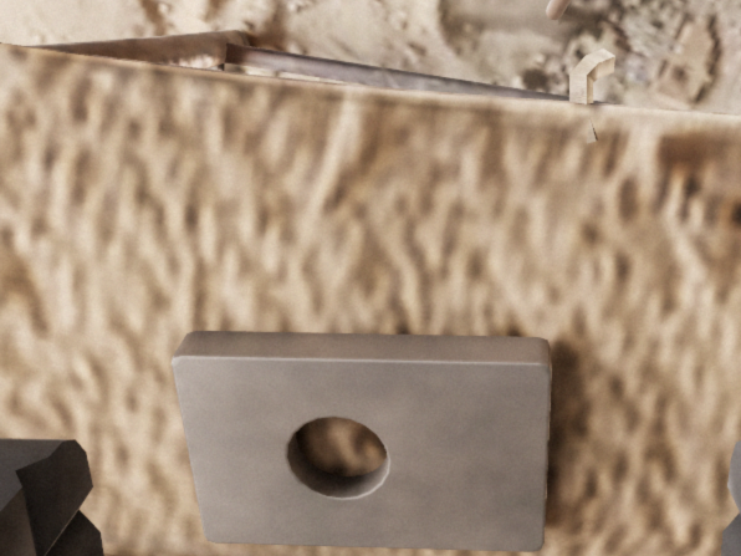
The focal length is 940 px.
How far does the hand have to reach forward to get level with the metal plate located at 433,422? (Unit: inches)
0.5 in.

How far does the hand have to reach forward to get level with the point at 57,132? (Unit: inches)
0.8 in.

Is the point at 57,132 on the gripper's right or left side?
Left.

